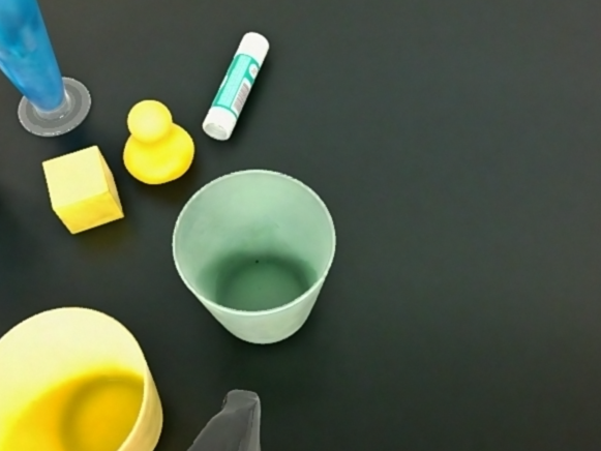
Which one is less deep in the scene, the green cup @ (254, 235) or the point at (287, 108)?

The green cup @ (254, 235) sits closer.

Depth estimate for the point at (57, 228), please.

That's 38.9 cm.

How far from the camera would you say the yellow cup @ (77, 401) is?

Estimated at 33.5 cm.

Say the depth of the yellow block @ (77, 178).

Its depth is about 36.4 cm.

The point at (65, 203): more than 77 cm from the lens or not?

No.

Find out if the yellow rubber duck @ (152, 153) is farther than 30 cm from the camera

Yes.

Where along the depth axis is the point at (588, 340), counting from the camera?

Looks like 35.3 cm.

Camera-to-point at (50, 152) range?

I'd say 41.5 cm.

